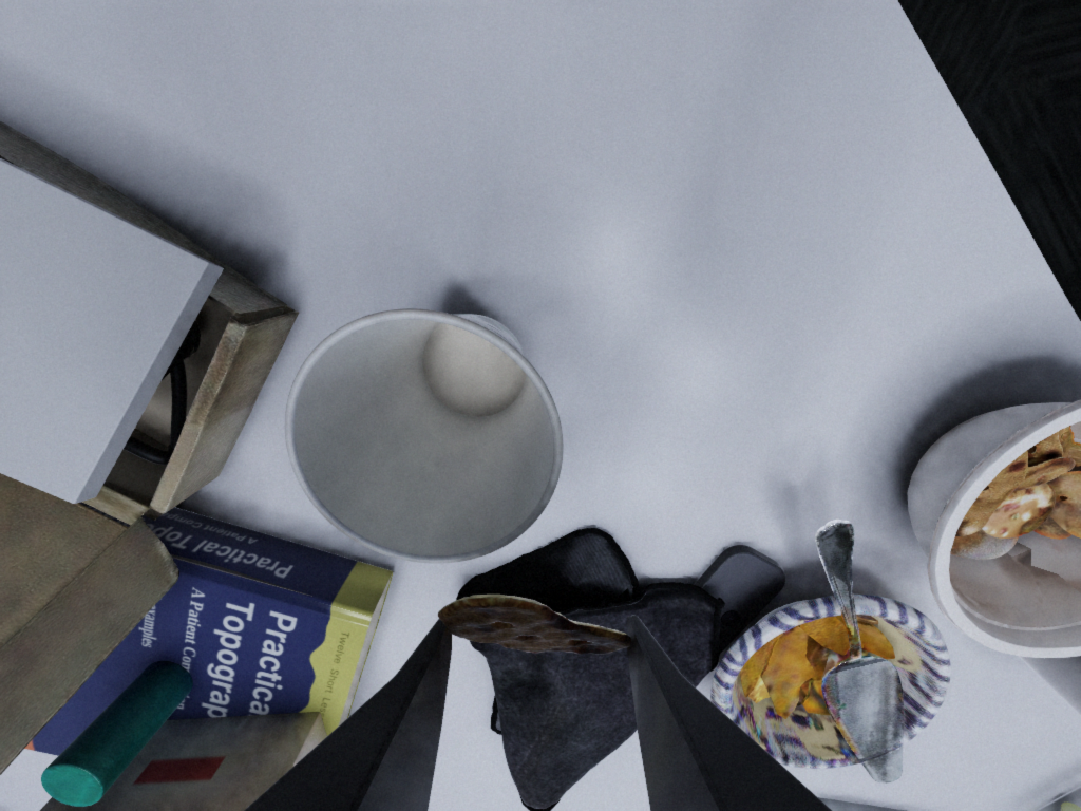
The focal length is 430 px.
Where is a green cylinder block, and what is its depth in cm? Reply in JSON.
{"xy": [127, 714], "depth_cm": 23.3}
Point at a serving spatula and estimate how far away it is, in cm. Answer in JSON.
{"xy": [872, 704], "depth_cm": 28.4}
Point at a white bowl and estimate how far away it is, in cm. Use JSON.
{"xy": [1004, 600], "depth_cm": 25.4}
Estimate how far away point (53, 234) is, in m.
0.171
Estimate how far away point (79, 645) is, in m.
0.193
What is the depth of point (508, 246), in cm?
22.8
